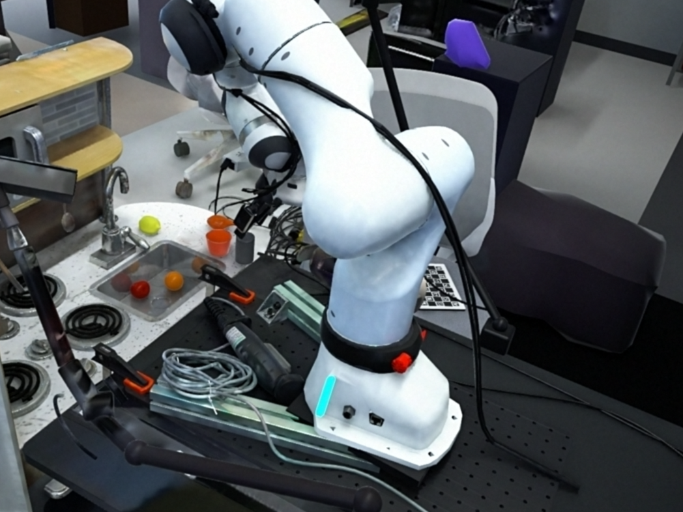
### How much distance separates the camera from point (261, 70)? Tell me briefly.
Roughly 799 millimetres.

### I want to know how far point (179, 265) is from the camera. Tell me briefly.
Approximately 1600 millimetres.

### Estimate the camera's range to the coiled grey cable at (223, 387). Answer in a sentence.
The depth is 960 millimetres.

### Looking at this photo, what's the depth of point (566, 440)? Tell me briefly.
1034 millimetres.

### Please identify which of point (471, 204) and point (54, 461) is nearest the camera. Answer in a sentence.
It's point (54, 461).

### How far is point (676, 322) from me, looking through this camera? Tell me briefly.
2557 millimetres, roughly.

